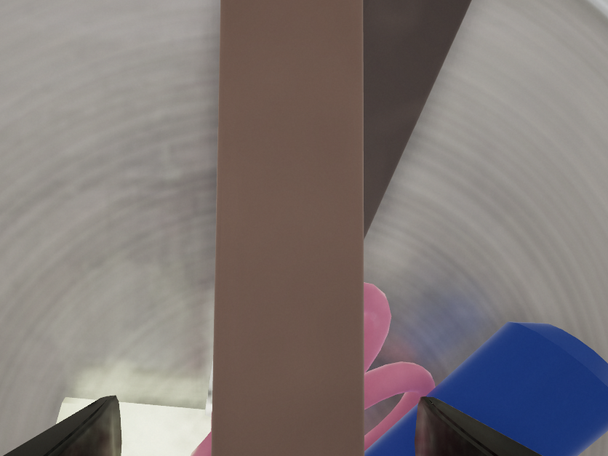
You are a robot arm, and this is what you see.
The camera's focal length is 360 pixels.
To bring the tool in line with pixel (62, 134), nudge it left.
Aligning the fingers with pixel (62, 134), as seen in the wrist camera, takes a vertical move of six centimetres up.
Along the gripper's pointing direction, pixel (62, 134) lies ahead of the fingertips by three centimetres.
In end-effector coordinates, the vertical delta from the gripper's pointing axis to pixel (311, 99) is six centimetres up.
